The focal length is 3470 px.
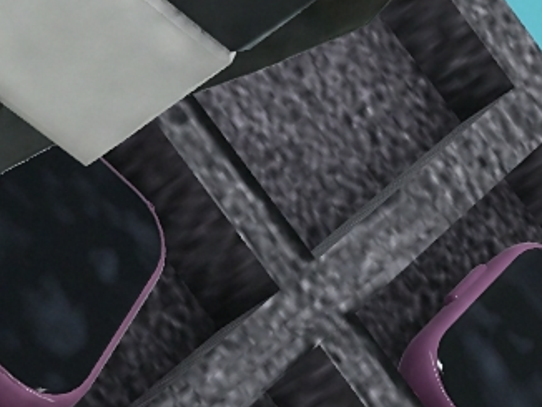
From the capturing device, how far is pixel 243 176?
1.696 feet

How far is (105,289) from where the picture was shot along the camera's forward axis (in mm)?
493

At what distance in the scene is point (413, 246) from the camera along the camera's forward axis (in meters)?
0.53

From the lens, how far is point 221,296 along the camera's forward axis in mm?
519

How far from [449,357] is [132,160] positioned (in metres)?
0.06

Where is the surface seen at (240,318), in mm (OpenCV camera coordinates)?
(-5, 17, 515)

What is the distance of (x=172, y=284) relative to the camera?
52.0 centimetres

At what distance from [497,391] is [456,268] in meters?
0.03

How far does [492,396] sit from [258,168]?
0.05m

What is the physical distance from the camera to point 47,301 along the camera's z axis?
1.593ft

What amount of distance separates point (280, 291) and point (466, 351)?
0.04m

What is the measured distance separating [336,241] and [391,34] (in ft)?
0.19

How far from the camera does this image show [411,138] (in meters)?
0.56

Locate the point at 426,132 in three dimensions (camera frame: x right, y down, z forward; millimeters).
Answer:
(25, -12, 567)

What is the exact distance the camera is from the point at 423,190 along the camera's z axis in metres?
0.54

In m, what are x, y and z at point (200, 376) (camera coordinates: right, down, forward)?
(-0.010, 0.025, 0.496)

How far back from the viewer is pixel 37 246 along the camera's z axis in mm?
489
